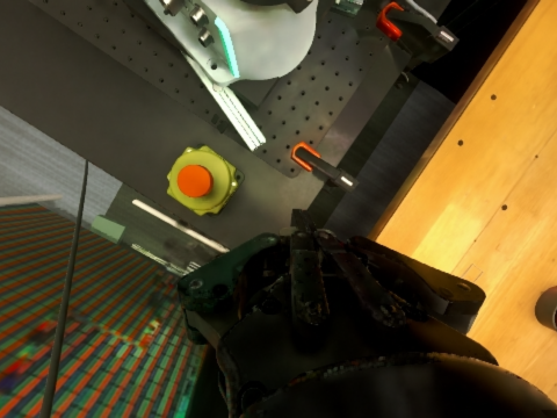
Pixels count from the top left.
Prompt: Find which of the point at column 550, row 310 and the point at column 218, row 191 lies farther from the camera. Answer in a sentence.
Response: Of the point at column 550, row 310 and the point at column 218, row 191, the one farther from the camera is the point at column 550, row 310.

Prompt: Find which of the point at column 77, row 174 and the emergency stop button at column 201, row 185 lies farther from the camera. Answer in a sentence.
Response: Of the point at column 77, row 174 and the emergency stop button at column 201, row 185, the one farther from the camera is the point at column 77, row 174.

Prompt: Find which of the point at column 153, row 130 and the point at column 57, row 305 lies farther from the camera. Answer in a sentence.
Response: Of the point at column 153, row 130 and the point at column 57, row 305, the one farther from the camera is the point at column 57, row 305.

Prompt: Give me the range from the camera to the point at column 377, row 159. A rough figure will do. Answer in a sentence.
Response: Measured from the camera, the point at column 377, row 159 is 1.24 m away.

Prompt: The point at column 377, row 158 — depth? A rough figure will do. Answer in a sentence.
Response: From the look of it, the point at column 377, row 158 is 1.24 m from the camera.

